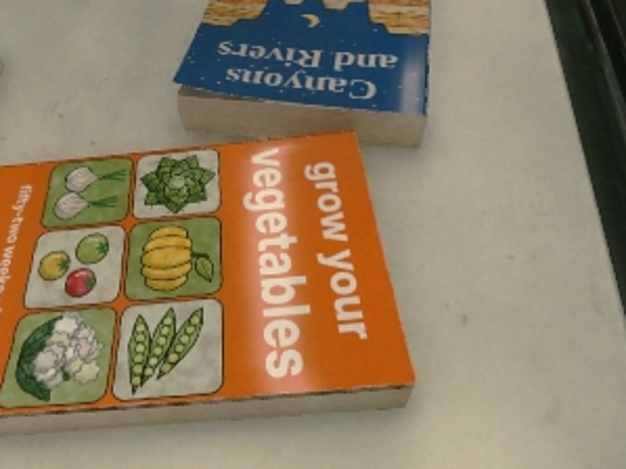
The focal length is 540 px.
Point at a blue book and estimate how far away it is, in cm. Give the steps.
Location: (361, 34)
Opposite edges: (201, 22), (431, 30)
Size in the image = sqrt((431 - 201)^2 + (30 - 22)^2) = 230 px
Physical size: about 13.0 cm
Distance from the camera = focal length * physical size / size in the image = 540 * 13.0 / 230 = 30.5 cm
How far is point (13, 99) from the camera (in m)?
0.343
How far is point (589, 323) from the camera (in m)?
0.226
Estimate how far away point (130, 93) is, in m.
0.335
